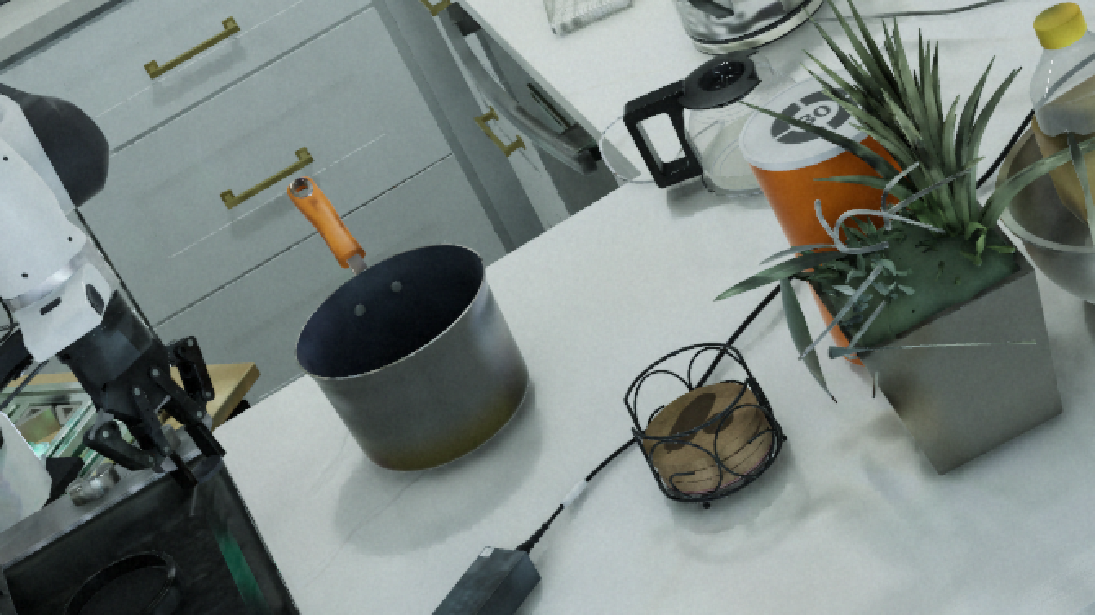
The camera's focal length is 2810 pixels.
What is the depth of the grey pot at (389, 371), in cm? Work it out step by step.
Real size ≈ 18.9 cm
Edge pixels: (293, 353), (486, 274)
Apparent size = √((486 - 293)² + (353 - 274)²) = 209 px
Distance = focal length × real size / apparent size = 2810 × 18.9 / 209 = 254.1 cm
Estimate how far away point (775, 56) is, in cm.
291.0
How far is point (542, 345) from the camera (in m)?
2.635
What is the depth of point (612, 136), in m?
2.919
